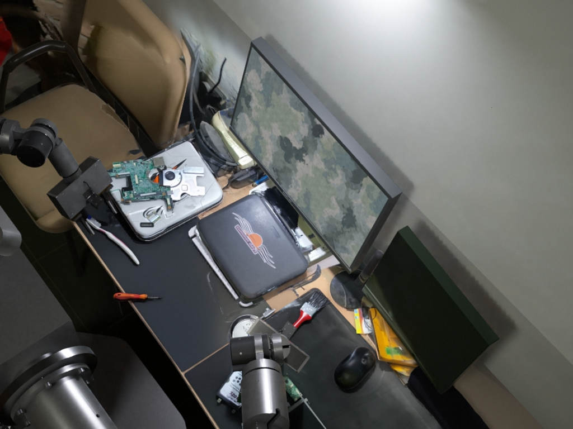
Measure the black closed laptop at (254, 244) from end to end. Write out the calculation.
Real size ~ 21.9 cm
Edges: (220, 268), (286, 222)
Size in the image = sqrt((286 - 220)**2 + (268 - 222)**2) = 80 px
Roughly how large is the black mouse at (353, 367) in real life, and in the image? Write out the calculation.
Real size ~ 12.3 cm
Edges: (337, 385), (371, 350)
Size in the image = sqrt((371 - 337)**2 + (385 - 350)**2) = 49 px
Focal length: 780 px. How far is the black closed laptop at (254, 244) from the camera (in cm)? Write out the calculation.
Depth = focal length * real size / size in the image = 780 * 21.9 / 80 = 213.5 cm
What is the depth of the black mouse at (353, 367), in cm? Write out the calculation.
Depth = focal length * real size / size in the image = 780 * 12.3 / 49 = 195.8 cm
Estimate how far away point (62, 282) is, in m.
2.767
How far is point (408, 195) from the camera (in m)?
1.818
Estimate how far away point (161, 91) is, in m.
2.216
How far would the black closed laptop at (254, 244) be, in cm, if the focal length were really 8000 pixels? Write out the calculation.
Depth = focal length * real size / size in the image = 8000 * 21.9 / 80 = 2190.0 cm
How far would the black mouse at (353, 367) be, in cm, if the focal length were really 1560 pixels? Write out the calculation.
Depth = focal length * real size / size in the image = 1560 * 12.3 / 49 = 391.6 cm
